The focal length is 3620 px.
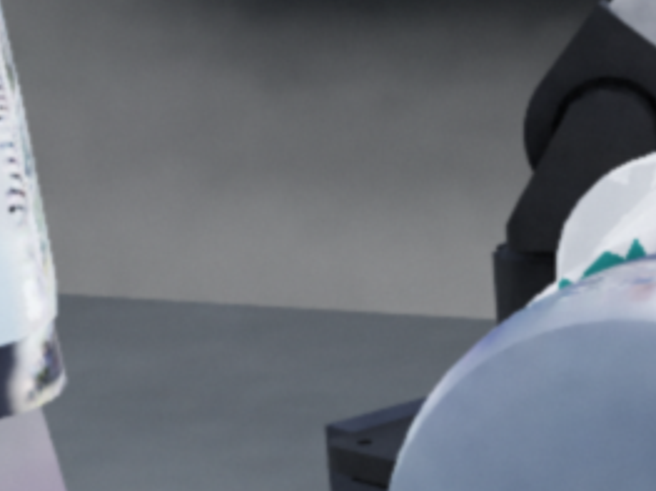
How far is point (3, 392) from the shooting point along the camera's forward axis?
2.416ft

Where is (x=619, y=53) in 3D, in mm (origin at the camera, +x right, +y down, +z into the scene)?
(102, -67, 1274)

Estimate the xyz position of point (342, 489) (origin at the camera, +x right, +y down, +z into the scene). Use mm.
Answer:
(6, 91, 1351)

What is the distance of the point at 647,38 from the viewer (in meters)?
1.270

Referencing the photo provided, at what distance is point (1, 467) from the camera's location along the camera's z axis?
761 mm

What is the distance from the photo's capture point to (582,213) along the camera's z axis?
1.793 ft

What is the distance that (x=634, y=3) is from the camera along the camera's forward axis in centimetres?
126.9

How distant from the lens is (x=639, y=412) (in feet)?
1.530

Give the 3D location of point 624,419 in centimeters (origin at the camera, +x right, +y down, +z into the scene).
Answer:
(3.8, 2.3, 46.8)

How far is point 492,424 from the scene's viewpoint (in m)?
0.479

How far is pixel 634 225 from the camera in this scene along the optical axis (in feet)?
1.704

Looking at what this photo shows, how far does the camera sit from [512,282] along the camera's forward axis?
131.0 centimetres
